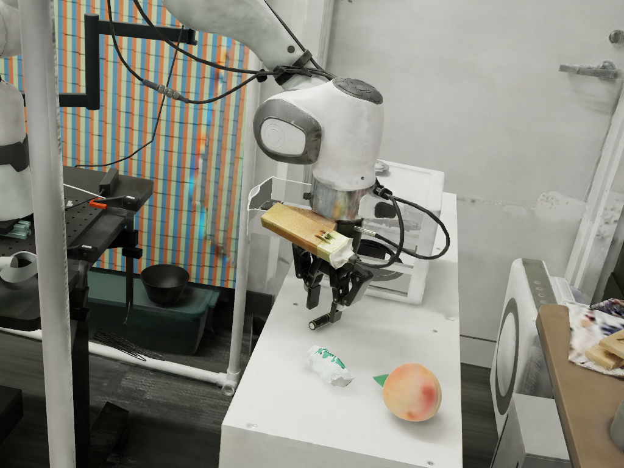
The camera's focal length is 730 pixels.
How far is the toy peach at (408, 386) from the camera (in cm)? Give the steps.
Real size ≈ 7.3 cm
Edges: (399, 365), (423, 420)
Size in pixels = √((423 − 399)² + (420 − 365)²) = 60 px
Depth = focal length × real size ÷ size in pixels = 730 × 7.3 ÷ 60 = 88.8 cm
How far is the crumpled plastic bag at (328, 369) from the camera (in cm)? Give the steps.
Real size ≈ 3.6 cm
Edges: (322, 379), (336, 357)
Size in pixels = √((336 − 322)² + (379 − 357)²) = 26 px
Depth = focal length × real size ÷ size in pixels = 730 × 3.6 ÷ 26 = 101.1 cm
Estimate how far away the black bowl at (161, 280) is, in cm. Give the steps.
Real size ≈ 13.1 cm
Edges: (143, 284), (186, 284)
Size in pixels = 186 − 143 = 43 px
Depth = focal length × real size ÷ size in pixels = 730 × 13.1 ÷ 43 = 222.4 cm
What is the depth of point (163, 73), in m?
2.153
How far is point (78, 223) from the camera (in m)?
1.413
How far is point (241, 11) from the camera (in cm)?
100.6
